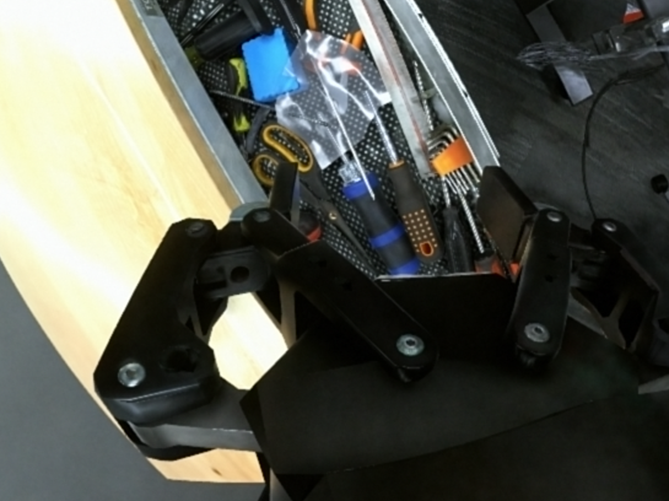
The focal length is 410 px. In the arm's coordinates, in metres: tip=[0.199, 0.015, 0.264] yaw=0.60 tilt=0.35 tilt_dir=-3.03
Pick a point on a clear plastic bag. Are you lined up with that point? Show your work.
Clear plastic bag: at (352, 87)
Spot straight below the gripper: (423, 115)
Offset right in the picture: about -0.064 m
Offset up in the picture: about 0.023 m
Picture right, in the arm's axes = (cos(yaw), sin(yaw)) = (cos(0.60), sin(0.60)) = (0.825, 0.565)
Picture up, in the arm's axes = (-sin(yaw), cos(yaw)) = (-0.565, 0.825)
Move = offset right * picture right + offset up * picture up = -0.064 * (0.825, 0.565) + 0.023 * (-0.565, 0.825) = (-0.066, -0.017) m
New position = tip + move = (0.199, 0.015) + (-0.066, -0.017) = (0.133, -0.002) m
Length of the move = sqrt((-0.066)^2 + (-0.017)^2) = 0.068 m
Lined up (within 0.02 m)? 0.068 >= 0.02, so no
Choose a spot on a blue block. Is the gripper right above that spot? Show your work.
Blue block: at (270, 81)
Spot straight below the gripper: (423, 115)
Offset right in the picture: about -0.141 m
Offset up in the picture: about 0.028 m
Picture right, in the arm's axes = (cos(yaw), sin(yaw)) = (cos(0.60), sin(0.60)) = (0.825, 0.565)
Picture up, in the arm's axes = (-sin(yaw), cos(yaw)) = (-0.565, 0.825)
Move = offset right * picture right + offset up * picture up = -0.141 * (0.825, 0.565) + 0.028 * (-0.565, 0.825) = (-0.132, -0.057) m
New position = tip + move = (0.199, 0.015) + (-0.132, -0.057) = (0.067, -0.042) m
Length of the move = sqrt((-0.132)^2 + (-0.057)^2) = 0.144 m
Lined up (within 0.02 m)? 0.144 >= 0.02, so no
